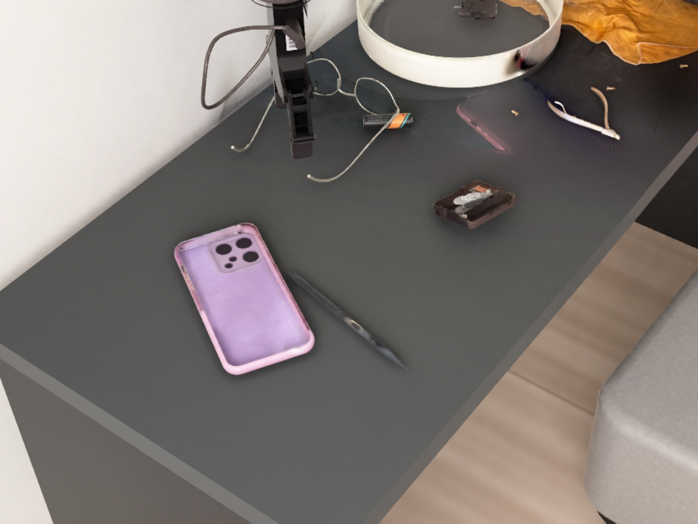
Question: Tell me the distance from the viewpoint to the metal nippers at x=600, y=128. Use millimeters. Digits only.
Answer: 1164

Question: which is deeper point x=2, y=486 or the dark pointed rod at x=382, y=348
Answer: point x=2, y=486

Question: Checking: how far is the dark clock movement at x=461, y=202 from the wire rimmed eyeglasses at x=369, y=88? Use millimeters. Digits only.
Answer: 181

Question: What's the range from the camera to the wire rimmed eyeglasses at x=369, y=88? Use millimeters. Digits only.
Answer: 1179

